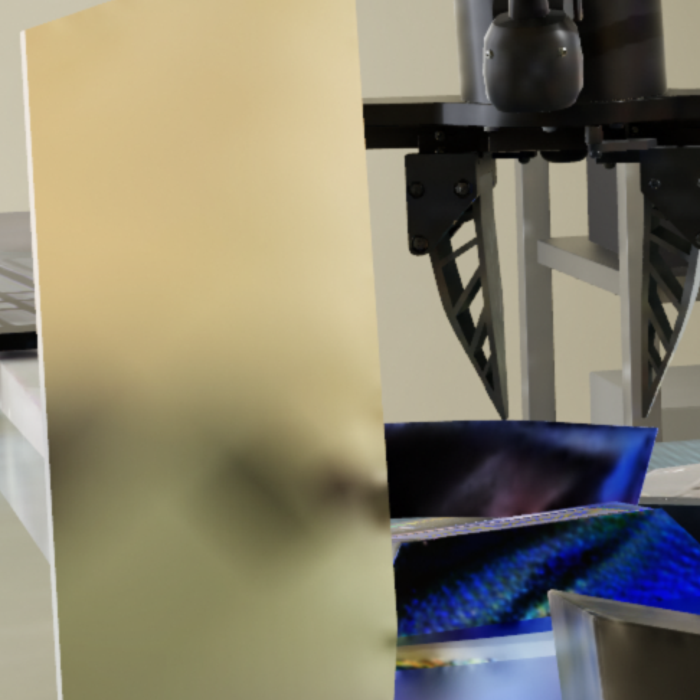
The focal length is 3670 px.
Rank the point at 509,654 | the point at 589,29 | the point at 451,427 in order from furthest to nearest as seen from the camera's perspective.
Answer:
the point at 589,29 → the point at 451,427 → the point at 509,654

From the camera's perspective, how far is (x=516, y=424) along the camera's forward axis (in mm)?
934

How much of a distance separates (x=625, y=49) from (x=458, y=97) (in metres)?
0.066

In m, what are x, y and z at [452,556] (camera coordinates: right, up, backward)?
(0.024, -0.048, -0.860)

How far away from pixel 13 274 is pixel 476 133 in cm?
24.2

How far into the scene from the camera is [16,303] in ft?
4.181

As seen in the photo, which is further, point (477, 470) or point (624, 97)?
point (624, 97)

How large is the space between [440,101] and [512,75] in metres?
0.070

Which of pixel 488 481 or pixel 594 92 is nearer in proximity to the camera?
pixel 488 481

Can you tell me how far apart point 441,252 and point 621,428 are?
256 mm

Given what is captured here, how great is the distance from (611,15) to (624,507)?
11.27 inches

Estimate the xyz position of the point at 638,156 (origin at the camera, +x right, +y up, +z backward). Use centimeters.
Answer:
(9.1, 6.1, -115.8)

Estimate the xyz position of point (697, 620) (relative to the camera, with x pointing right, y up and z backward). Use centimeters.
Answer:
(7.2, -5.6, -75.6)

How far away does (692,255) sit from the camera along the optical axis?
3.821 feet

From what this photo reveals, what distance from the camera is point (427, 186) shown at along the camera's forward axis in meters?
1.173

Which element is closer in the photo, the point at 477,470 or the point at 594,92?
the point at 477,470

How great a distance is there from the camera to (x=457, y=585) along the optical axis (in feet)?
2.799

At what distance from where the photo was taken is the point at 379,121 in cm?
117.8

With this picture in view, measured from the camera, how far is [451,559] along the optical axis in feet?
2.820

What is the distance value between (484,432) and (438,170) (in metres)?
0.250

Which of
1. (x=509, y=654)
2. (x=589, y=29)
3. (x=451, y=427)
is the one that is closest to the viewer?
(x=509, y=654)

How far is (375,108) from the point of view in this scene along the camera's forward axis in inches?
46.37

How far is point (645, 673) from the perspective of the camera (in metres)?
0.703
